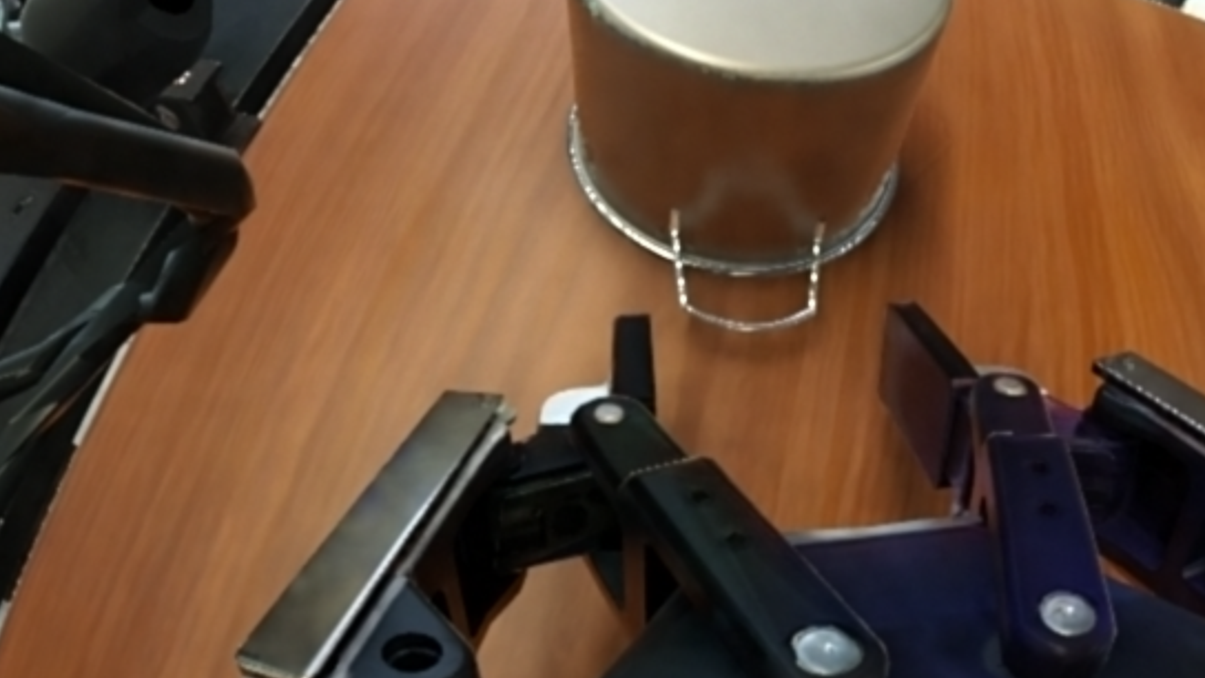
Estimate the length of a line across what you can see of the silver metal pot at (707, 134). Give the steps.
Physical size ≈ 8.0 cm
Opposite edges: (569, 31), (903, 136)
Size in pixels = √((903 - 569)² + (136 - 31)²) = 350 px
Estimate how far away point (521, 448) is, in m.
0.125
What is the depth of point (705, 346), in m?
0.203
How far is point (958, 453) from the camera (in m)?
0.131
